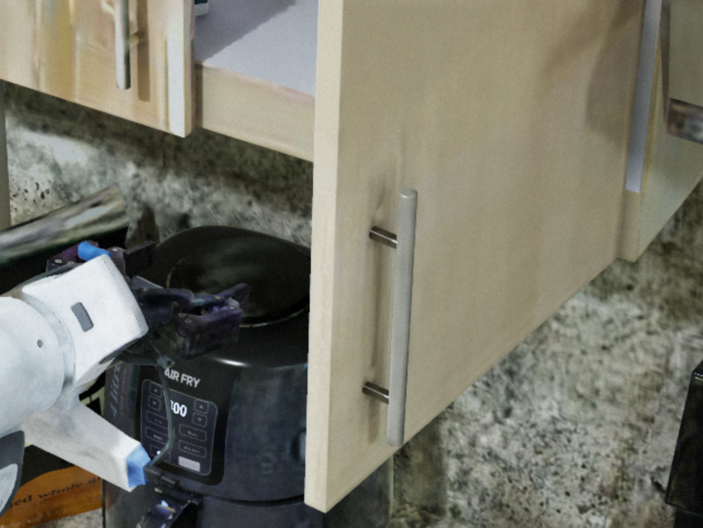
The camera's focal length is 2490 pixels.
**Question:** Looking at this photo, is the surface at [524, 438] farther from the camera than the surface at [645, 205]? Return a boolean.
**Answer:** true

**Question:** What depth does the camera see the surface at [696, 375] at?
**Answer:** 2.31m

**Question:** The surface at [90, 514] — depth?
**Answer:** 2.64m

**Question:** Tell me the distance from the viewpoint to the surface at [70, 59].
**Answer:** 2.17m

**Question:** Give the 3D distance separating the surface at [645, 205] and the surface at [542, 450].
**Answer:** 0.60m

**Question:** is the camera less than 1.3m away from the surface at [473, 150]
Return a boolean.
**Answer:** false

**Question:** What distance separates the surface at [542, 450] from the camera?
**Answer:** 2.54m

